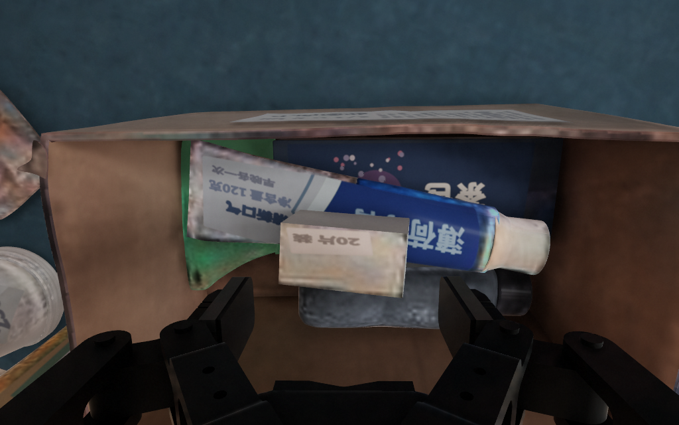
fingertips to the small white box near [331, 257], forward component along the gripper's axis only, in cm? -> 3.4 cm.
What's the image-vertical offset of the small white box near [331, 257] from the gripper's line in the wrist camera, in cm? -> Up by 0.5 cm.
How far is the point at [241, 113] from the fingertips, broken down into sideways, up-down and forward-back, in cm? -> Left by 6.4 cm / up by 7.4 cm / forward by 9.6 cm.
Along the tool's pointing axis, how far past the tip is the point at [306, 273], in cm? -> 3.6 cm.
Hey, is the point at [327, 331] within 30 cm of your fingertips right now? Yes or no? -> Yes.
